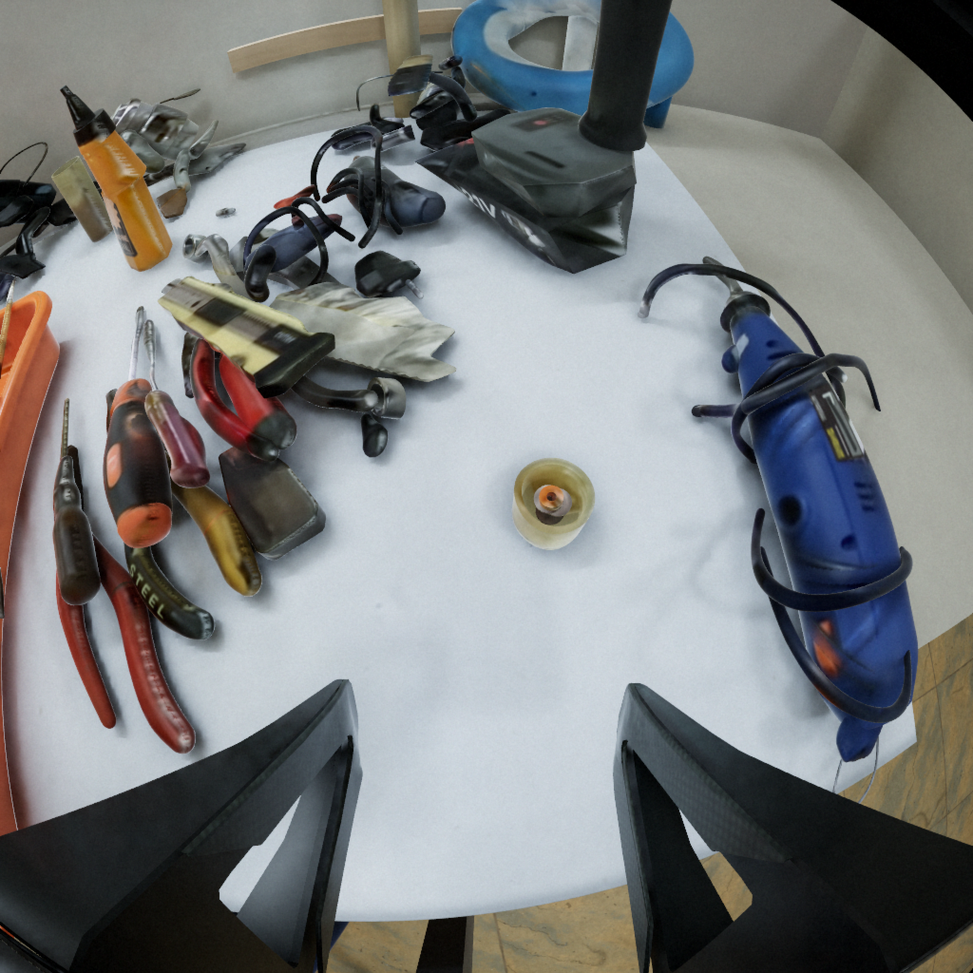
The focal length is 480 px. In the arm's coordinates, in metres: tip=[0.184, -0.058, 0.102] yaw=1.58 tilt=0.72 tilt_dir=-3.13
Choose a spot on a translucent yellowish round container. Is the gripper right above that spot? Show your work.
Translucent yellowish round container: at (555, 474)
Spot straight below the gripper: (484, 698)
Offset right in the image ≈ 0.027 m
Offset up in the image ≈ 0.085 m
Image right, in the arm's axes = (cos(yaw), sin(yaw)) = (cos(1.58), sin(1.58)) = (-0.009, 1.000)
Image up, in the arm's axes = (-sin(yaw), cos(yaw)) = (-1.000, -0.009)
Move = offset right * image right + offset up * image up = 0.027 * (-0.009, 1.000) + 0.085 * (-1.000, -0.009) = (-0.085, 0.026) m
Target = tip + move = (0.184, -0.058) + (-0.085, 0.026) = (0.099, -0.032) m
Length of the move = sqrt((-0.085)^2 + 0.026^2) = 0.089 m
Lined up (within 0.02 m)? 0.089 >= 0.02, so no
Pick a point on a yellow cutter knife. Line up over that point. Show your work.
Yellow cutter knife: at (213, 315)
Spot straight below the gripper: (484, 698)
Offset right in the image ≈ -0.136 m
Offset up in the image ≈ 0.160 m
Image right, in the arm's axes = (cos(yaw), sin(yaw)) = (cos(1.58), sin(1.58)) = (-0.009, 1.000)
Image up, in the arm's axes = (-sin(yaw), cos(yaw)) = (-1.000, -0.009)
Move = offset right * image right + offset up * image up = -0.136 * (-0.009, 1.000) + 0.160 * (-1.000, -0.009) = (-0.159, -0.137) m
Target = tip + move = (0.184, -0.058) + (-0.159, -0.137) = (0.025, -0.195) m
Length of the move = sqrt((-0.159)^2 + (-0.137)^2) = 0.210 m
Lined up already (within 0.02 m)? 0.210 >= 0.02, so no
